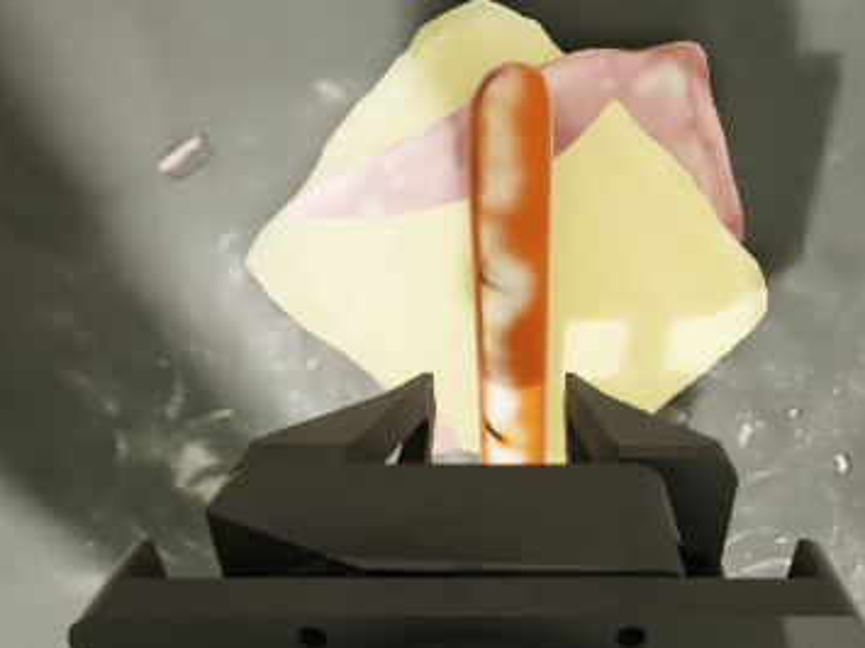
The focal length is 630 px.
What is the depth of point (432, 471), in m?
0.099
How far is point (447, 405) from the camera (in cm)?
23.0
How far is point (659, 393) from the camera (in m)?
0.237
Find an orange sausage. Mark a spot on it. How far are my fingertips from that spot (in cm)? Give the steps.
Where the fingertips would meet: pixel (499, 391), depth ≈ 18.2 cm
Orange sausage: pixel (503, 198), depth ≈ 16.5 cm
Ahead = object depth - fingertip depth = 16.5 - 18.2 = -1.7 cm
Right of the fingertips ≈ 0.1 cm
Down from the fingertips ≈ -5.2 cm
Distance = sqrt(ahead^2 + right^2 + down^2) = sqrt((-1.7)^2 + 0.1^2 + (-5.2)^2) = 5.5 cm
